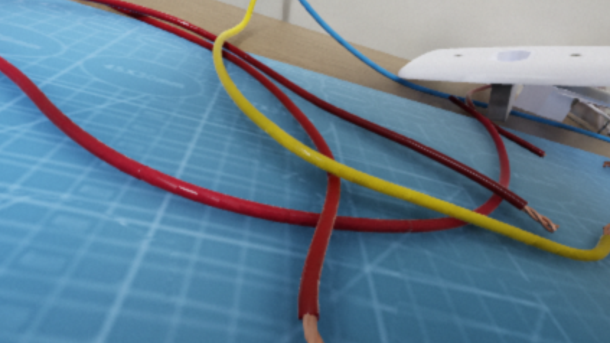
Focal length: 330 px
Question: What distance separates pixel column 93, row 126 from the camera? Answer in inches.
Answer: 3.5 inches

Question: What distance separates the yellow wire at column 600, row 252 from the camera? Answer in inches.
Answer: 4.7 inches

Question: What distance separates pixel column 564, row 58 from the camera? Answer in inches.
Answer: 7.9 inches

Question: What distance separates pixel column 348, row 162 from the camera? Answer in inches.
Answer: 4.7 inches

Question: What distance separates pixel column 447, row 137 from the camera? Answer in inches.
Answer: 6.8 inches

